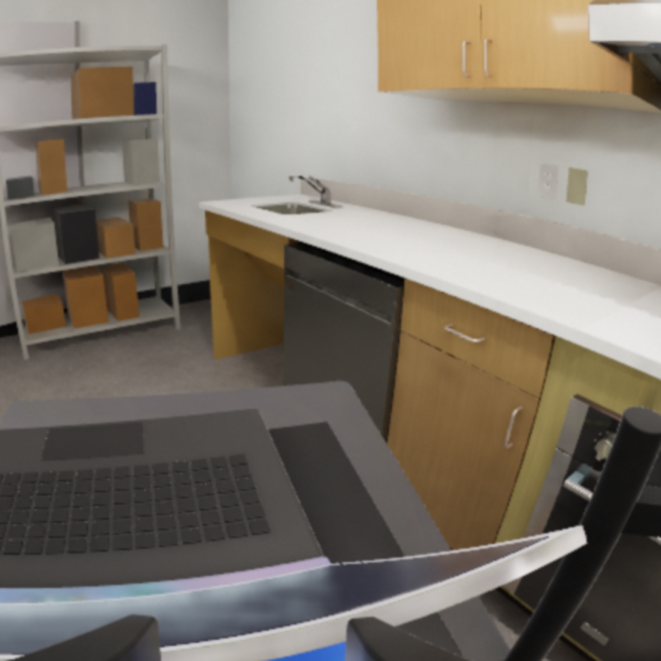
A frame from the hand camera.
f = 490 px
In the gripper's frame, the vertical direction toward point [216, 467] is down.
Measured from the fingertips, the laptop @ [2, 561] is 0.363 m away.
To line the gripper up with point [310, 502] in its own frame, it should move 0.045 m to the right and 0.076 m down.
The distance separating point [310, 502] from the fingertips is 0.405 m.
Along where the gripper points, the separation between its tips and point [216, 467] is 0.400 m.
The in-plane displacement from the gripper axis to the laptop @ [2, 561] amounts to 0.210 m to the left and 0.112 m down.
